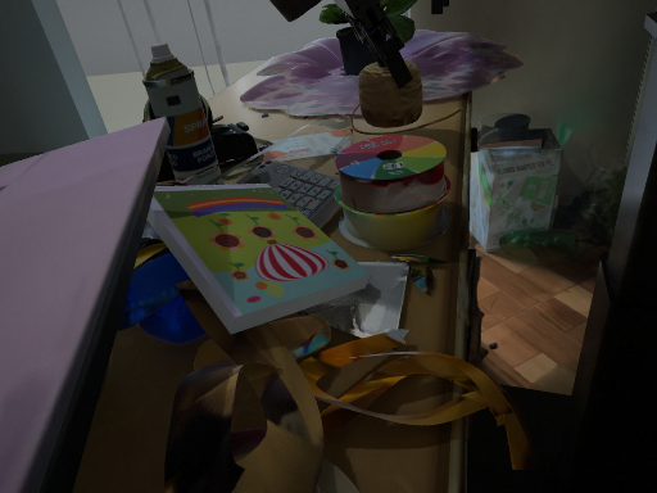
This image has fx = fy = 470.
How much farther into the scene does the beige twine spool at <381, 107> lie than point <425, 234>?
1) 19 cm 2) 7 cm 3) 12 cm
1
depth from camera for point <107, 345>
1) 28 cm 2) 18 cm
2
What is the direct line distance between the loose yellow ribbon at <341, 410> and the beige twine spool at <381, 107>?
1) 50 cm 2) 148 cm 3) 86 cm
1
